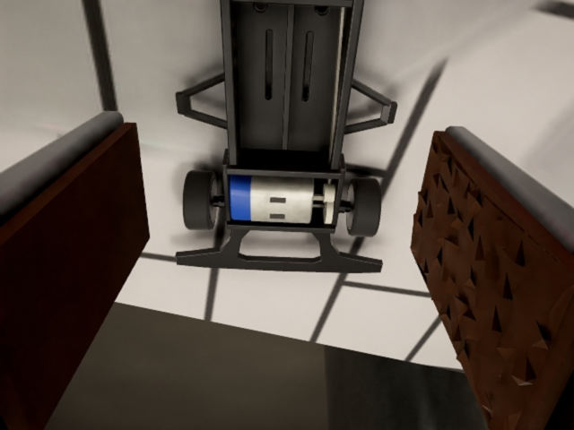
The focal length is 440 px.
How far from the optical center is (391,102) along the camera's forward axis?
0.13m

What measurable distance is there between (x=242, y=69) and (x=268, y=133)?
0.073ft

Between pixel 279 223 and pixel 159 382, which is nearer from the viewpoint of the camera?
pixel 279 223

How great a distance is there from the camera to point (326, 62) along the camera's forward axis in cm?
12.5

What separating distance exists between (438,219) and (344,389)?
40.1 cm

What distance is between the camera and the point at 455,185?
6.8 centimetres

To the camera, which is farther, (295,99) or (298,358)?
(298,358)

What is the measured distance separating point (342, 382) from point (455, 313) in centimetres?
41.0

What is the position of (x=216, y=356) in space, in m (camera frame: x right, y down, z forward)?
(-0.270, 0.542, 1.704)

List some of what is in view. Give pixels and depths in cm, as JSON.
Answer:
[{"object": "black chassis", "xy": [300, 161], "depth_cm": 14.1}]

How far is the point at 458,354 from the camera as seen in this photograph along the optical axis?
63mm

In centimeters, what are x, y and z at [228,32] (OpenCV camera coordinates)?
(-1.5, -4.5, 11.0)

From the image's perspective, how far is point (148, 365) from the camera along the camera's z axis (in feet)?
5.79

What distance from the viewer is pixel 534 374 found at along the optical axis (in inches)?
1.81

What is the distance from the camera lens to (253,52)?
0.12 metres

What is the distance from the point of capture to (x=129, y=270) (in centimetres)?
7.9

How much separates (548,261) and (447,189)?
0.096 feet

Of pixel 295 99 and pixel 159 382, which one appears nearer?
pixel 295 99
